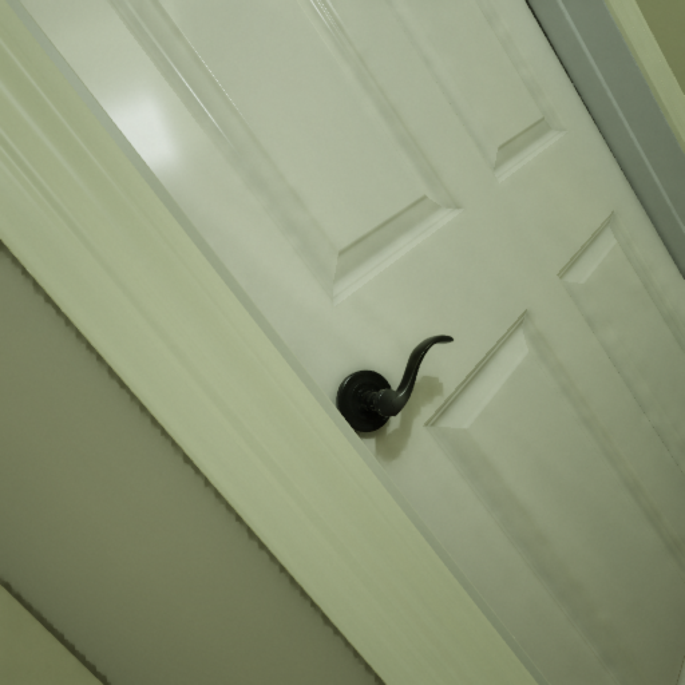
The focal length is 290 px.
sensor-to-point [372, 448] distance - 31.0 cm
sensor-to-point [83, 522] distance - 12.1 cm
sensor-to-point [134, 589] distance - 12.3 cm
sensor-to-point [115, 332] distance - 12.3 cm
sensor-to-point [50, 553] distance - 11.5 cm
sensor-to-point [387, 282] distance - 34.7 cm
